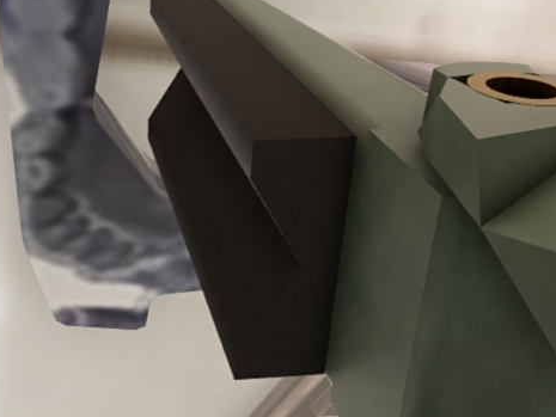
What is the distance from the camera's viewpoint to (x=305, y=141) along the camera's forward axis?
53 millimetres

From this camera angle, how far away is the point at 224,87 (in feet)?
0.200

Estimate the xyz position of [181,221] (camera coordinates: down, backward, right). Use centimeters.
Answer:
(0.1, -8.1, -1.1)

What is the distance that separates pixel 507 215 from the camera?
3.9 cm

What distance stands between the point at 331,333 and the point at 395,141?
18 mm

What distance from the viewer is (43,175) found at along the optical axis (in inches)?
3.92

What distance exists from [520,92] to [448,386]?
19mm

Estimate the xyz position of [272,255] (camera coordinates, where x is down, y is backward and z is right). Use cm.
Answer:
(0.4, -6.2, -0.1)

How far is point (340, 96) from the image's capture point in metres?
0.059

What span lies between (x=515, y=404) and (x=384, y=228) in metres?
0.013

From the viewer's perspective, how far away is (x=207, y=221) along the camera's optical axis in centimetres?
7.3

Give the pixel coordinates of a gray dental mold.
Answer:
(110, 277)

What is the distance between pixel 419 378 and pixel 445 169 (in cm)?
1.4

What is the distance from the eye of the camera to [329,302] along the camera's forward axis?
0.061m

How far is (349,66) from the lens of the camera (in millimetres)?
65
